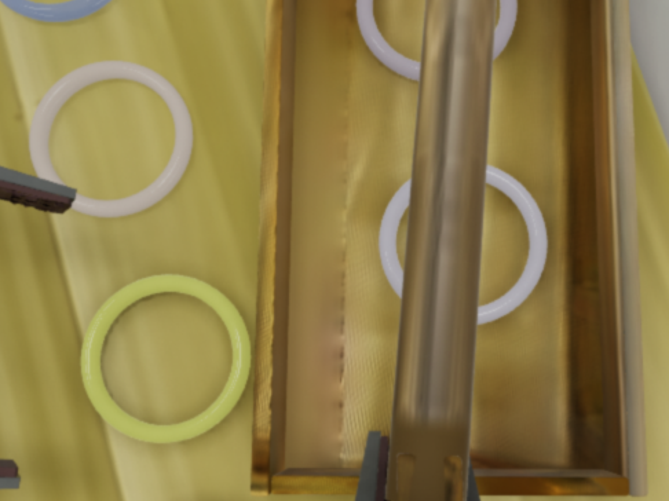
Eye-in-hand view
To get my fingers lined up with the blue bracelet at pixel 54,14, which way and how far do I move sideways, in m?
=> I'd say 0.163 meters to the left.
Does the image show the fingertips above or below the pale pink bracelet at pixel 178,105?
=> In the image, the fingertips are below the pale pink bracelet at pixel 178,105.
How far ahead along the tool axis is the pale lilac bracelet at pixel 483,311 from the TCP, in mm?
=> Close to 97 millimeters.
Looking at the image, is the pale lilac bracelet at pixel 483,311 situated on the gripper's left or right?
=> It's right for the pale lilac bracelet at pixel 483,311.
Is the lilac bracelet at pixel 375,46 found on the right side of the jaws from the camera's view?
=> No.
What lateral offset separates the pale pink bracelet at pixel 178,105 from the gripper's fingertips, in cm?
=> 10.5 centimeters to the left to line up with the pale pink bracelet at pixel 178,105.
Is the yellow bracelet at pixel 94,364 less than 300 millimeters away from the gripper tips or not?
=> Yes.
